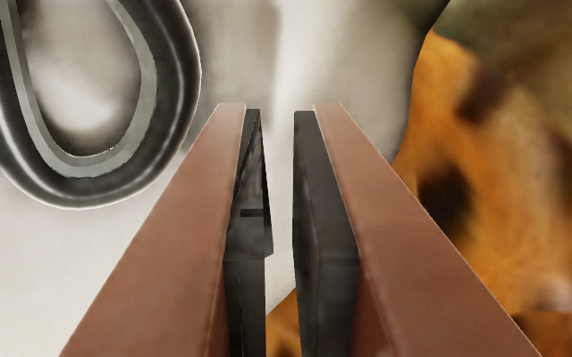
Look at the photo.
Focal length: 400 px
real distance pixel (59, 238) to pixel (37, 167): 3 centimeters
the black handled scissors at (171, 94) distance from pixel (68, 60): 2 centimeters
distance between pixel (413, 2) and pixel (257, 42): 3 centimeters
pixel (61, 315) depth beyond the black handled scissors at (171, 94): 3 centimeters
